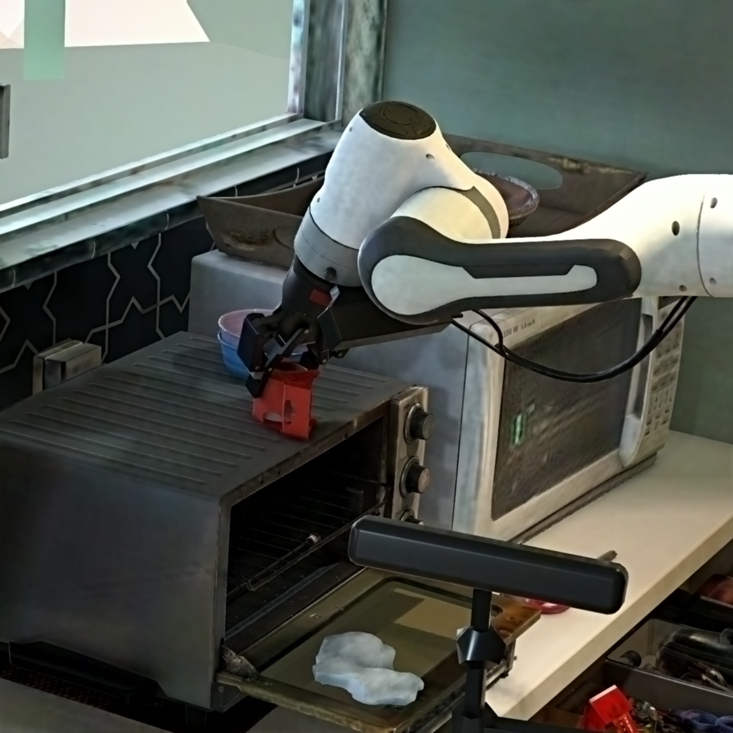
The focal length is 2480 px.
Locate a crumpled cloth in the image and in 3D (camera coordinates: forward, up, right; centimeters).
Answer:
(359, 658), at (237.3, -27.9, -0.6)

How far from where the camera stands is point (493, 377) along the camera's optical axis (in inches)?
107.02

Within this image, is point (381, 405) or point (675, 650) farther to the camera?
point (675, 650)

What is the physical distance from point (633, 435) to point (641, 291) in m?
0.872

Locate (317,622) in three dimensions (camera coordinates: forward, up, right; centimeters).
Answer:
(249.6, -25.7, -4.9)

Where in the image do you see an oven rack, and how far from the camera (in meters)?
[268, 577], 2.392 meters

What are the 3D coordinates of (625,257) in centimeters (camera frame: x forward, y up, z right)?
(217.8, 9.5, 22.7)

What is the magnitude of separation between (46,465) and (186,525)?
162mm

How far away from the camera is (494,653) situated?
5.087 feet

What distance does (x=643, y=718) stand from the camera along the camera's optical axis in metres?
2.859

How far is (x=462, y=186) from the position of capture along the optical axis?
7.545 ft

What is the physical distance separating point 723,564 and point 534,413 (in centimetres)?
56.5

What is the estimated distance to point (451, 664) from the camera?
95.84 inches

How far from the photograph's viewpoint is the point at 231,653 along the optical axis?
2365mm

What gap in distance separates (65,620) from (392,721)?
0.352 m

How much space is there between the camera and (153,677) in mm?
2398

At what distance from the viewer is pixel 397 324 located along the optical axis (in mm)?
2372
